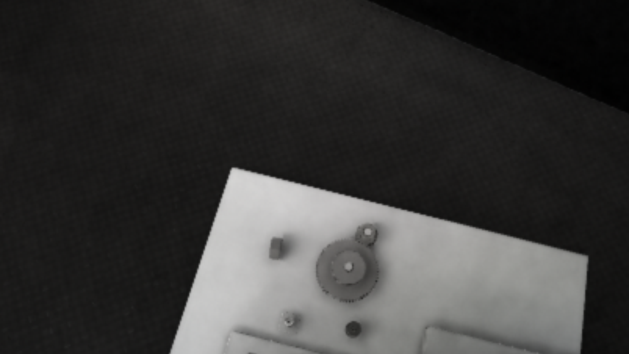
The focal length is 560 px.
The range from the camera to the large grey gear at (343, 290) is 54.6 cm.
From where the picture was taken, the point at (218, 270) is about 56.0 cm away.
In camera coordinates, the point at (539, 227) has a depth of 59.1 cm.
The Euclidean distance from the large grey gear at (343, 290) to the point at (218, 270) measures 12.5 cm.
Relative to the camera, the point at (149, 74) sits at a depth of 64.3 cm.
